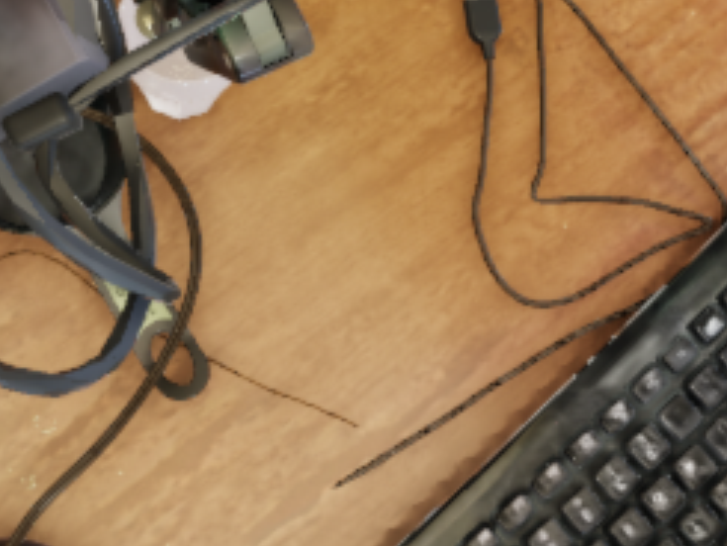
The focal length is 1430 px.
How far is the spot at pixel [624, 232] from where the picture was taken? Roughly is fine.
63 centimetres
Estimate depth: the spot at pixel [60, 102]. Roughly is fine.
35 centimetres
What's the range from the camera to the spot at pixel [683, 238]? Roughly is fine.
63 centimetres
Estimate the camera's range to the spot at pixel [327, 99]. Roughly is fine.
63 centimetres
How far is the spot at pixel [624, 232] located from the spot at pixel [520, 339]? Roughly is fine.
7 centimetres
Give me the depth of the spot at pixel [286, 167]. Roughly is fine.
62 centimetres
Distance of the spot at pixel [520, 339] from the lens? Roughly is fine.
61 centimetres
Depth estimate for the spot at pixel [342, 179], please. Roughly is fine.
62 centimetres
